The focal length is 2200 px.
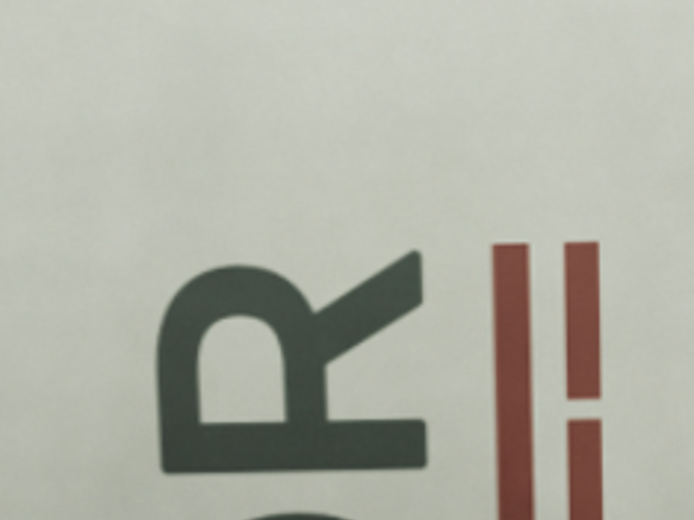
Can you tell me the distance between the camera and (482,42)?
0.128m

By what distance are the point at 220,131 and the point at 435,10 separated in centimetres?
1.4

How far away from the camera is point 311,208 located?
0.425 feet

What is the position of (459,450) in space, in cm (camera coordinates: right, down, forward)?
(0.7, 1.1, 13.1)

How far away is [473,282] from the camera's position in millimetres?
130

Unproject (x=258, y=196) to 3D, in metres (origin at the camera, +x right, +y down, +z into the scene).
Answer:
(-0.005, -0.004, 0.130)

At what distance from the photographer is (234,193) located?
13.0 cm

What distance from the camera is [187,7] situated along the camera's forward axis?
5.06 inches

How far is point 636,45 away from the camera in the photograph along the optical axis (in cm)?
12.7

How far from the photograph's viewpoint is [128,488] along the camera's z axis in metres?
0.133

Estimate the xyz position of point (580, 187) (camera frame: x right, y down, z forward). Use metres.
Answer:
(0.014, -0.004, 0.129)

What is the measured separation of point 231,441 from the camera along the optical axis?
0.132 metres

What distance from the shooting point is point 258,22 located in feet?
0.421
